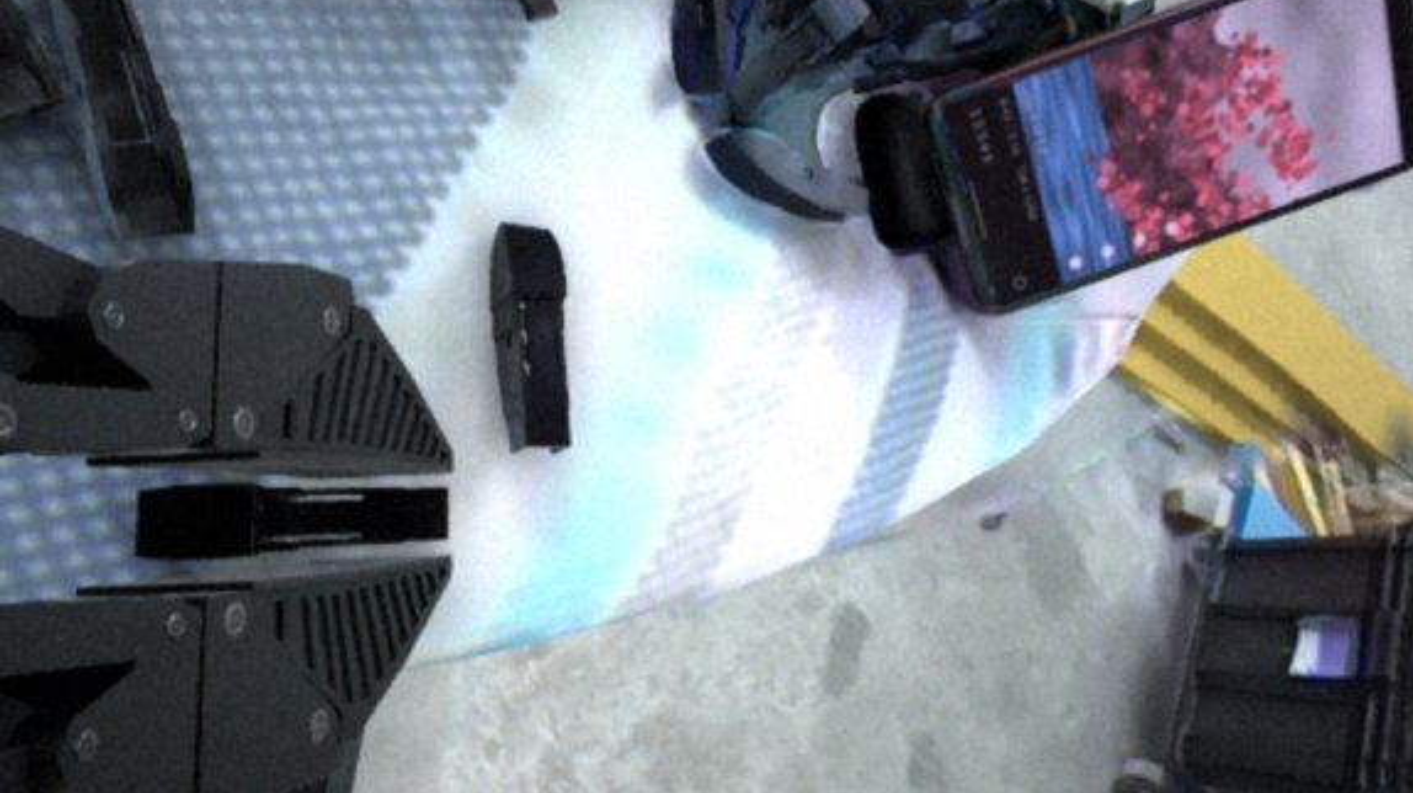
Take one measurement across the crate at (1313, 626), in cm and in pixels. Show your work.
Actual size ≈ 30.1 cm
Opposite edges: (1199, 644), (1410, 672)
Apparent size = √((1410 - 1199)² + (672 - 644)²) = 213 px
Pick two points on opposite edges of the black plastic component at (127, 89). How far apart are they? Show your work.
Actual size ≈ 1.6 cm
Opposite edges: (78, 101), (157, 82)
Apparent size = √((157 - 78)² + (101 - 82)²) = 81 px
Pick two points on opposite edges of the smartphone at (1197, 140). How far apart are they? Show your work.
Actual size ≈ 7.6 cm
Opposite edges: (1153, 15), (1231, 233)
Apparent size = √((1231 - 1153)² + (233 - 15)²) = 232 px
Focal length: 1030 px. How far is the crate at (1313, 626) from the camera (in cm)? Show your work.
Depth = focal length × actual size / apparent size = 1030 × 30.1 / 213 = 145.6 cm
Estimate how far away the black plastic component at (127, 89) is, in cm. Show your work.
Depth = focal length × actual size / apparent size = 1030 × 1.6 / 81 = 20.3 cm
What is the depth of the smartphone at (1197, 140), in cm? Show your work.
Depth = focal length × actual size / apparent size = 1030 × 7.6 / 232 = 33.7 cm
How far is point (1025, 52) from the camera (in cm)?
37.4
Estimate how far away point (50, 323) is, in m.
0.109
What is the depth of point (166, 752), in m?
0.117
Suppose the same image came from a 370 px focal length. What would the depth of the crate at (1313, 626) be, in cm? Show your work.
Depth = focal length × actual size / apparent size = 370 × 30.1 / 213 = 52.3 cm
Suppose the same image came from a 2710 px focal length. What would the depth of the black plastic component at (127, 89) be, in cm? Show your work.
Depth = focal length × actual size / apparent size = 2710 × 1.6 / 81 = 53.5 cm
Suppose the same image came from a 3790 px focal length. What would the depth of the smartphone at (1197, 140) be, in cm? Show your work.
Depth = focal length × actual size / apparent size = 3790 × 7.6 / 232 = 124.2 cm
